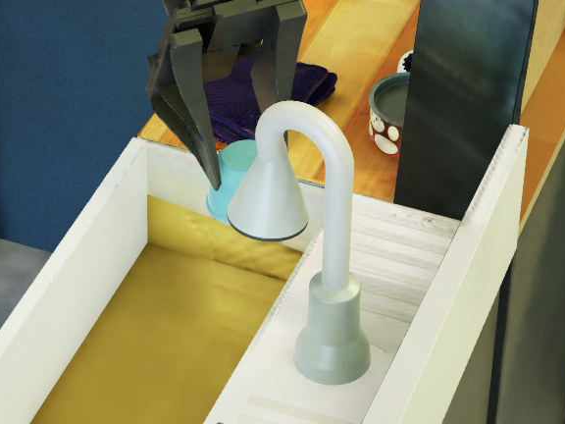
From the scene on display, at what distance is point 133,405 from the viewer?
169.3 cm

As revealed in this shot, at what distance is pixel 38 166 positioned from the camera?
7.864 feet

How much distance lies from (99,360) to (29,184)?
71.3cm

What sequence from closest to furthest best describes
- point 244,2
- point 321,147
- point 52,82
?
1. point 321,147
2. point 244,2
3. point 52,82

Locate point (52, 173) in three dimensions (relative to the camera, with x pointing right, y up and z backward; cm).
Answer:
(-22.8, 3.8, -239.6)

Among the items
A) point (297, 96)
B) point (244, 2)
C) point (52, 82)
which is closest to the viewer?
point (244, 2)

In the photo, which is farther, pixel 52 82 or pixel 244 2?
pixel 52 82

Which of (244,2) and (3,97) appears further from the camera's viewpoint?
(3,97)

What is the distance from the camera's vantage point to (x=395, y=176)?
174.0cm

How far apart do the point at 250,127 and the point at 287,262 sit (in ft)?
0.343

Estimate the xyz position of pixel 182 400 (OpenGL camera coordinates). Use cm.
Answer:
(-7.0, -13.3, -169.8)

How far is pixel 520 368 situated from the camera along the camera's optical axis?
190.9cm

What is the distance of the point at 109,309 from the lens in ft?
5.798

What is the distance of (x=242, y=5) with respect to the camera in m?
1.588

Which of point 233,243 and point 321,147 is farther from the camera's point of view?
point 233,243

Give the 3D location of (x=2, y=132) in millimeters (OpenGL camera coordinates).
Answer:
(-276, 78, -2387)

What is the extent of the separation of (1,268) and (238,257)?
0.697 metres

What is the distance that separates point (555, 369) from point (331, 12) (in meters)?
0.409

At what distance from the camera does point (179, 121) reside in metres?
1.654

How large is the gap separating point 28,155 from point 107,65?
0.539ft

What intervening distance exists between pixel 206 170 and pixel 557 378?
0.589 metres

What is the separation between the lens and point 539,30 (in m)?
1.784

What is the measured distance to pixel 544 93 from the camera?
5.960 feet
